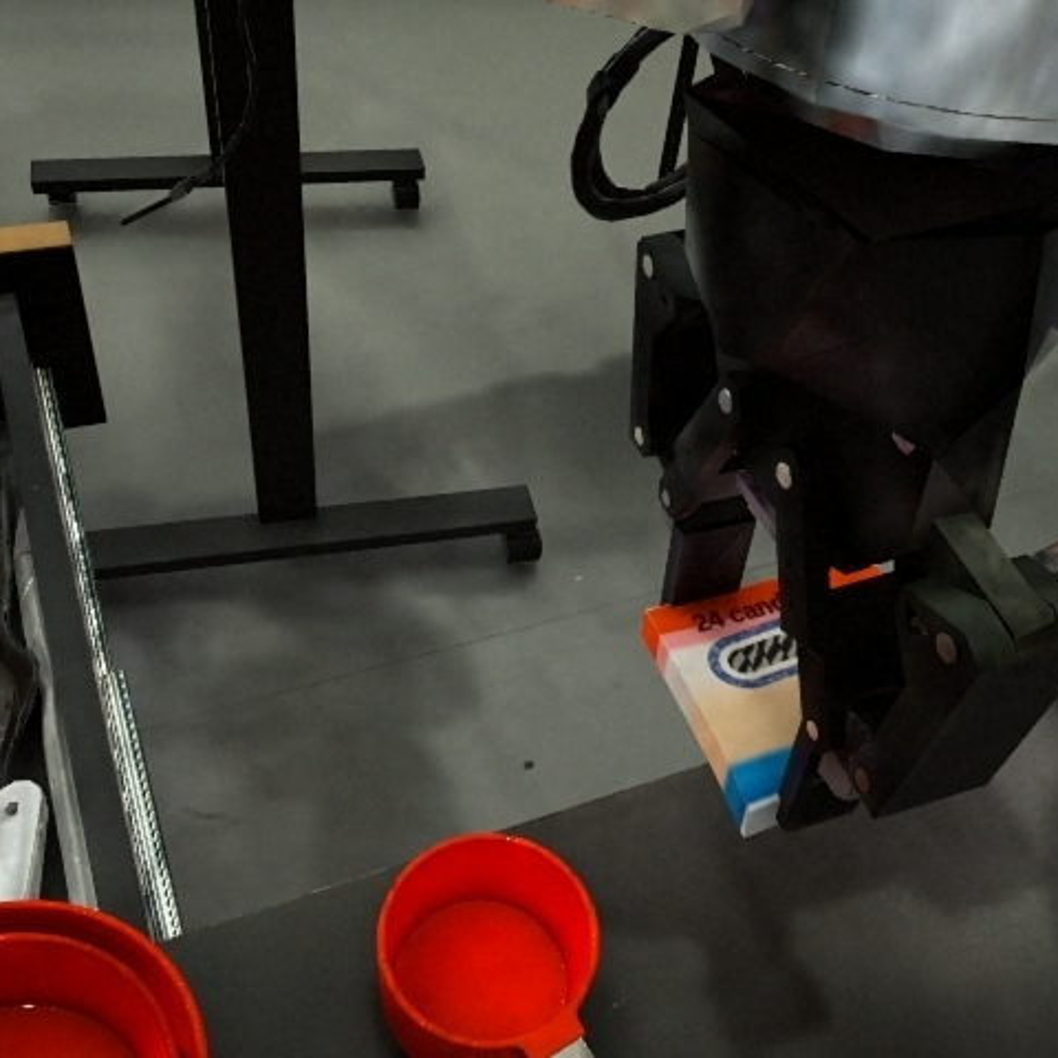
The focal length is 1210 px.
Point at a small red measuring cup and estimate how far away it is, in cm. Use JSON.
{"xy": [481, 933], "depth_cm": 32.3}
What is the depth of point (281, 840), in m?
1.233
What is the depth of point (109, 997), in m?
0.279
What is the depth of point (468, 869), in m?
0.316
